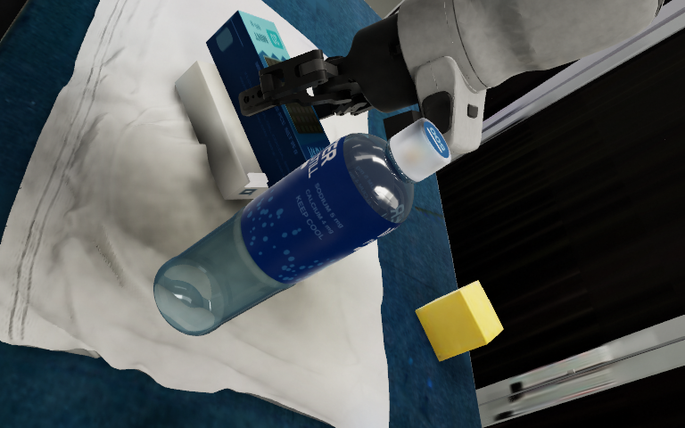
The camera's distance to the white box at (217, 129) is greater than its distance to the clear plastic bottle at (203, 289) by fourteen centimetres.
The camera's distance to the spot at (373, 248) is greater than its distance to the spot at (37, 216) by thirty-one centimetres.
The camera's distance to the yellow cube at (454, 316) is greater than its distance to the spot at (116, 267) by twenty-seven centimetres.
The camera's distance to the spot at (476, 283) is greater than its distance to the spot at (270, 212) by thirty-eight centimetres.
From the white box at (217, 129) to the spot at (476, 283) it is thirty-nine centimetres.
